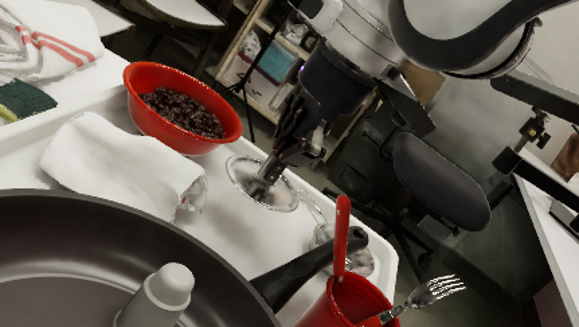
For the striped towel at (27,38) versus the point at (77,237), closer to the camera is the point at (77,237).
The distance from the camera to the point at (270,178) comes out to 61.0 cm.
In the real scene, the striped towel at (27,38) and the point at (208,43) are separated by 177.2 cm, point to point.
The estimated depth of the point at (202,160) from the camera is 72.1 cm.
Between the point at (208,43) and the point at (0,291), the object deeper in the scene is the point at (208,43).
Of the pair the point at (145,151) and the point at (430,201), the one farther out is the point at (430,201).
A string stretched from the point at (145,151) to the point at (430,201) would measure 165.3 cm.
